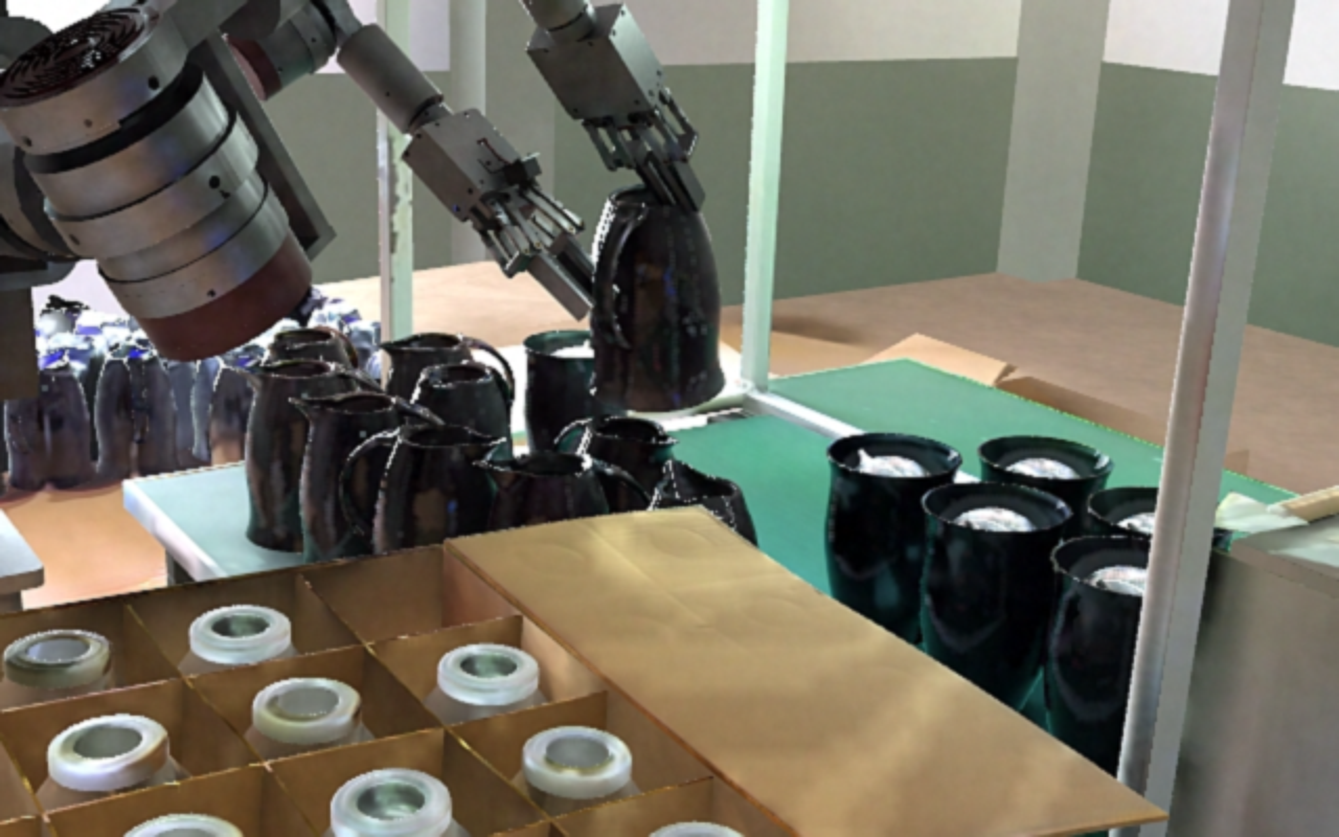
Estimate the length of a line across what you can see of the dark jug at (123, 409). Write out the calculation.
Actual size ~ 12.1 cm
Endpoints: (94, 411), (175, 408)
Apparent size = sqrt((175 - 94)**2 + (411 - 408)**2) = 81 px
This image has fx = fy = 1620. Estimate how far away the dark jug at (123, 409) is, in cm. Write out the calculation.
Depth = focal length * actual size / apparent size = 1620 * 12.1 / 81 = 242.0 cm
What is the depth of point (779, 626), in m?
1.050
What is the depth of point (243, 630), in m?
0.993
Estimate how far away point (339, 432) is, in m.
1.602
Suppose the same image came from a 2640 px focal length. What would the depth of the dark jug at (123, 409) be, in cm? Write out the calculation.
Depth = focal length * actual size / apparent size = 2640 * 12.1 / 81 = 394.4 cm
